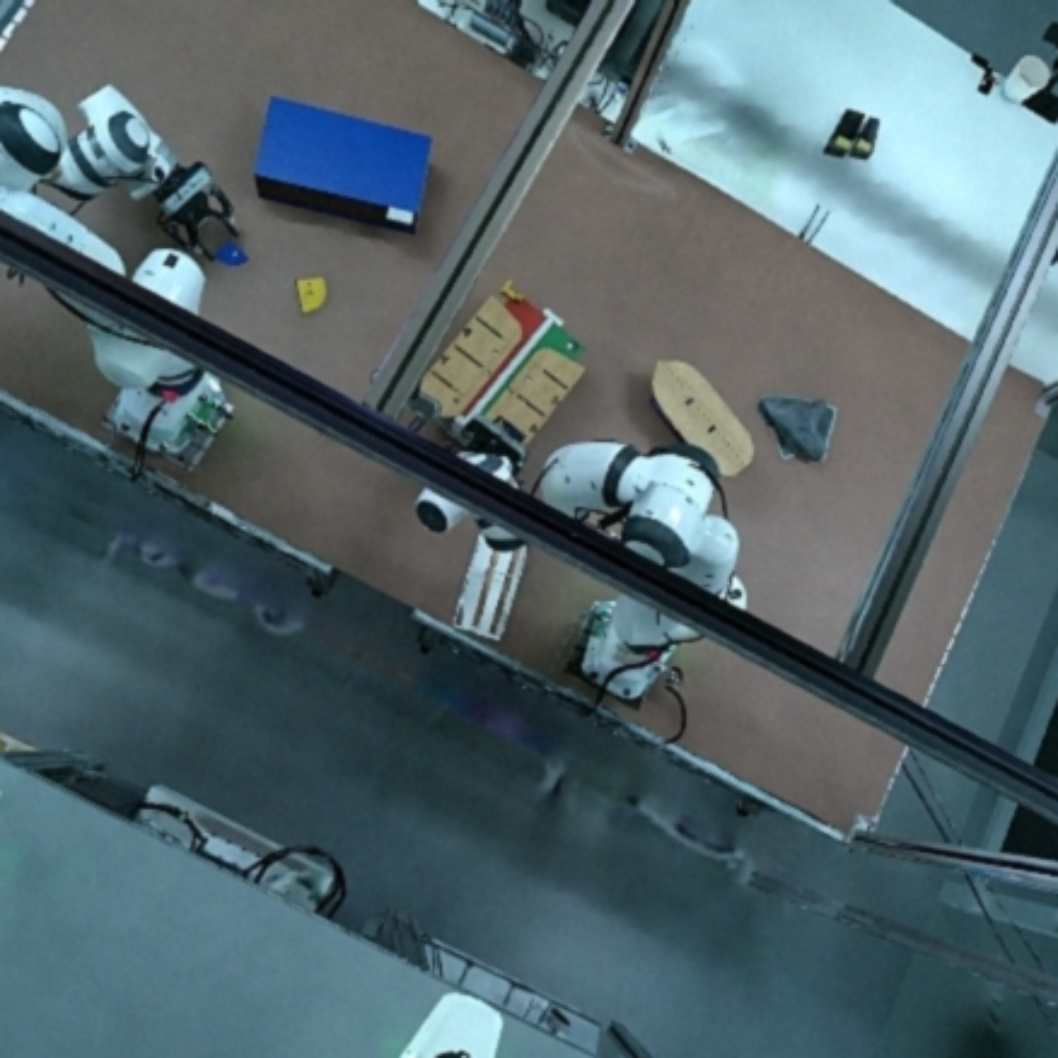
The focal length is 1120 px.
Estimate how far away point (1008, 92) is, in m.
2.807
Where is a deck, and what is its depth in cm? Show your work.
Pixel: (740, 452)
Edges: (657, 362), (742, 468)
Size in pixels = sqrt((742 - 657)^2 + (468 - 362)^2) = 136 px
True size ≈ 29.3 cm
Depth = focal length * true size / size in pixels = 1120 * 29.3 / 136 = 241.3 cm
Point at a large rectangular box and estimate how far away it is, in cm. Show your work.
Pixel: (295, 141)
Edges: (261, 146), (424, 185)
Size in pixels = sqrt((424 - 261)^2 + (185 - 146)^2) = 168 px
True size ≈ 33.1 cm
Depth = focal length * true size / size in pixels = 1120 * 33.1 / 168 = 220.7 cm
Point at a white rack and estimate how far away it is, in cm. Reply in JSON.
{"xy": [479, 609], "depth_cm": 221.4}
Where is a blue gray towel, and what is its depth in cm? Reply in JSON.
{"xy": [798, 428], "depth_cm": 251.8}
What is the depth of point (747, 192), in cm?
263.9
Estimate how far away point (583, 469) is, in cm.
176.7
